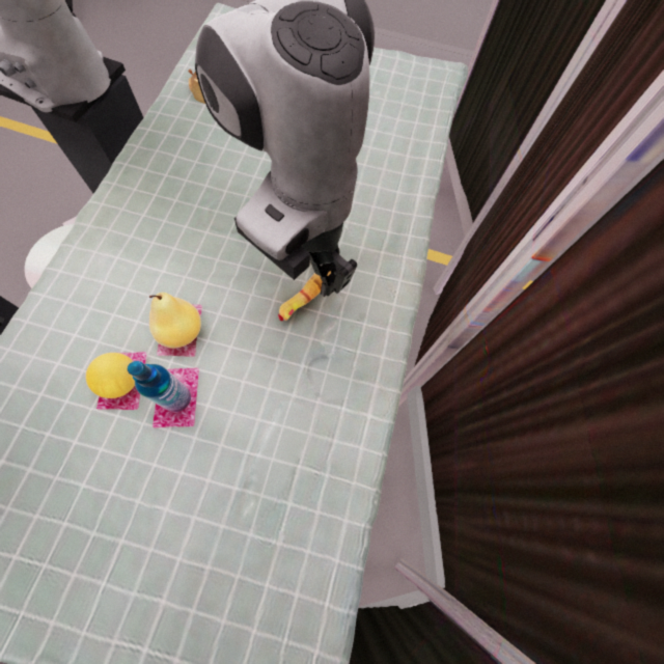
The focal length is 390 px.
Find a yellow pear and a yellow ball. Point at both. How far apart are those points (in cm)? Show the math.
Yellow pear: pixel (168, 311), depth ≈ 54.3 cm
Yellow ball: pixel (105, 372), depth ≈ 51.2 cm
Difference across the image ≈ 10.8 cm
Depth difference = 54.3 - 51.2 = 3.1 cm
Straight-line distance = sqrt(difference across the image^2 + depth difference^2) = sqrt(10.8^2 + 3.1^2) = 11.2 cm
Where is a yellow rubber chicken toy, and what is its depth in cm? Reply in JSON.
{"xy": [307, 292], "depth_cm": 61.8}
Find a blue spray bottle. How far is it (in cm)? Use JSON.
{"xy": [175, 395], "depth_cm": 50.8}
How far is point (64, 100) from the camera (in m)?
0.753
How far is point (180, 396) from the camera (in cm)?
52.2
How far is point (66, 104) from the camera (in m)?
0.760
